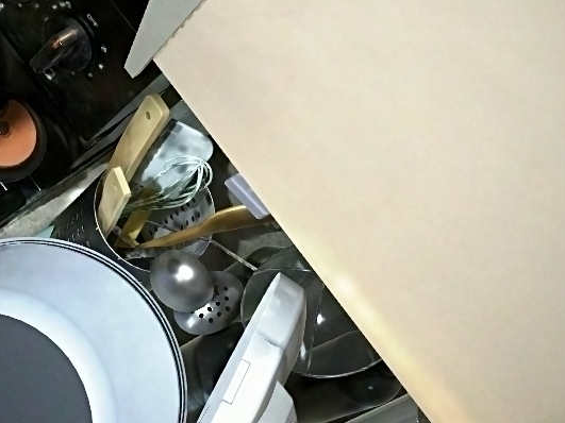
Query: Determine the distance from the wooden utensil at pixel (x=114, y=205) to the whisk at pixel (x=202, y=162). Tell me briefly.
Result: Approximately 0.120 meters.
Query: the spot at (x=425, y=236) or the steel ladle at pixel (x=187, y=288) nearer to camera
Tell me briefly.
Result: That would be the spot at (x=425, y=236).
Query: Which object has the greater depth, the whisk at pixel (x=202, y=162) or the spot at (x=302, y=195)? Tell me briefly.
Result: The whisk at pixel (x=202, y=162).
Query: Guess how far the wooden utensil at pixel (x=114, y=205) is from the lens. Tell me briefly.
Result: Roughly 1.176 meters from the viewpoint.
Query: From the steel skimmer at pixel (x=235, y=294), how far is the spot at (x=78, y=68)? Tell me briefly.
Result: That's roughly 0.245 meters.
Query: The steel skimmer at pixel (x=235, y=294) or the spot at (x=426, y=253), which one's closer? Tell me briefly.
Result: Should be the spot at (x=426, y=253).
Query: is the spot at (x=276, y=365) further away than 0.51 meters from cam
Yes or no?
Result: Yes
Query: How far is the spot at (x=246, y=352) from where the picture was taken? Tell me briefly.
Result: Somewhere near 0.943 meters.
